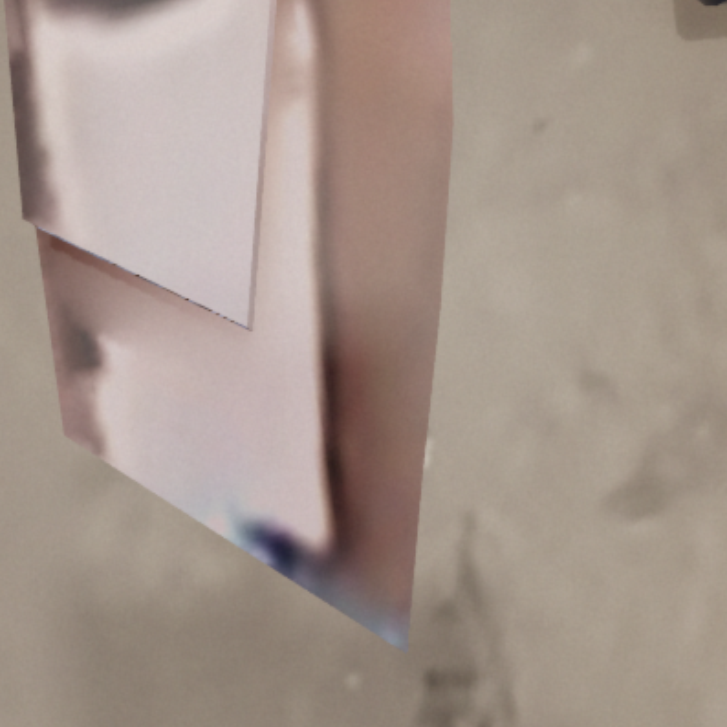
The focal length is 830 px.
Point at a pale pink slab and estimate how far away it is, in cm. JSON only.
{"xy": [184, 145], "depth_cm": 13.1}
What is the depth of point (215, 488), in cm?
15.6
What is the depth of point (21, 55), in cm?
13.0
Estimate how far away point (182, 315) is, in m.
0.15
